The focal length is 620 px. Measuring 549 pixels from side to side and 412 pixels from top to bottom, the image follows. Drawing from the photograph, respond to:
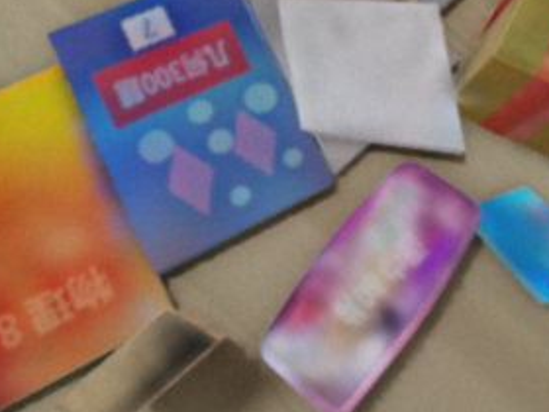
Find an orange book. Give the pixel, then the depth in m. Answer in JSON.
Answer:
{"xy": [53, 291], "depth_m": 0.504}

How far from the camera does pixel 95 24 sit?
0.544 metres

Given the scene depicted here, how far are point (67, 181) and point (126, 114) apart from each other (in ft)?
0.238

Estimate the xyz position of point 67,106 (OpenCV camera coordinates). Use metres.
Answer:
(-0.170, -0.083, 0.532)

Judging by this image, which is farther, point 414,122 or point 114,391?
point 414,122

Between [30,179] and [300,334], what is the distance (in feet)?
0.827

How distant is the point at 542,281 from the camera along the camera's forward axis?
525 mm

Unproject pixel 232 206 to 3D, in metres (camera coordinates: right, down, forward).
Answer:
(-0.033, 0.000, 0.520)

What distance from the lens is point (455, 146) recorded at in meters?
0.535

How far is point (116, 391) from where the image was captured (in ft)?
1.180

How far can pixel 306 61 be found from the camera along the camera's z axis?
1.781ft

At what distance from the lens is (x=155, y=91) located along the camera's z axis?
0.536m

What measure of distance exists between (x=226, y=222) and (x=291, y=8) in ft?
0.659

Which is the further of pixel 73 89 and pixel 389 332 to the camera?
pixel 73 89

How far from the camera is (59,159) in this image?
52.4 centimetres

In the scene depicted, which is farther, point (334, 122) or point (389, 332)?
point (334, 122)

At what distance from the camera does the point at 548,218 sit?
0.535 meters

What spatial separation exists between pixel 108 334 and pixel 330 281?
0.179m
